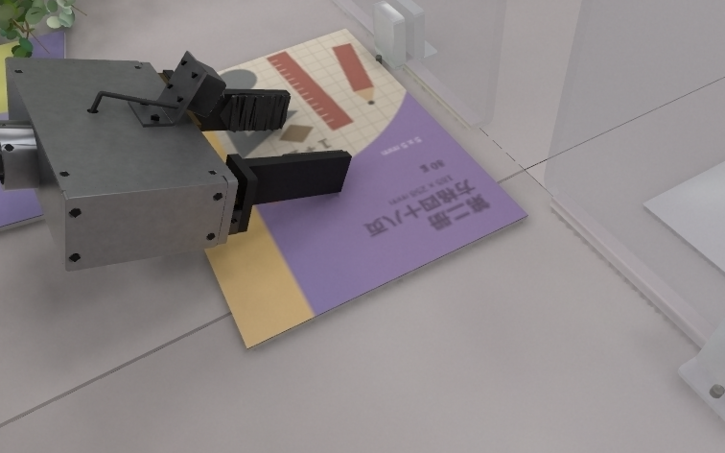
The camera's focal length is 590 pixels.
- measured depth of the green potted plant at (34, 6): 0.524 m
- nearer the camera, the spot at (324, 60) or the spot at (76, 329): the spot at (76, 329)
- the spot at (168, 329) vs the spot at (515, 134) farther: the spot at (515, 134)
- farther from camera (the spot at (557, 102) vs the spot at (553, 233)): the spot at (557, 102)
